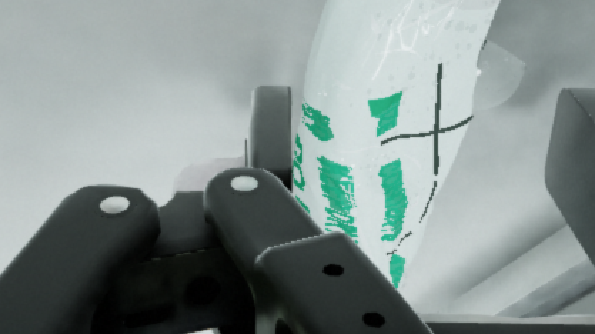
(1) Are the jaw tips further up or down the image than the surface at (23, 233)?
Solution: up
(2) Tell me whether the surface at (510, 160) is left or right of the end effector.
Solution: right
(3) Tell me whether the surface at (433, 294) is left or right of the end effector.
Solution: right
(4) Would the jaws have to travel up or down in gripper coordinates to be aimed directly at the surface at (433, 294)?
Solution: down
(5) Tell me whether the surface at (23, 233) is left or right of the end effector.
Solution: left
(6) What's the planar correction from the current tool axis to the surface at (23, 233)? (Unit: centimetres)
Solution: left: 9.7 cm, down: 5.1 cm
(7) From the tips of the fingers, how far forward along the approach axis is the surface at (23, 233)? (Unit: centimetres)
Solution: 3.6 cm
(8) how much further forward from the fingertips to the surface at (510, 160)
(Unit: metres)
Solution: 0.024 m
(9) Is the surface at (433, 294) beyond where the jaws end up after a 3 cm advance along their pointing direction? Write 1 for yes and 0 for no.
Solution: 1
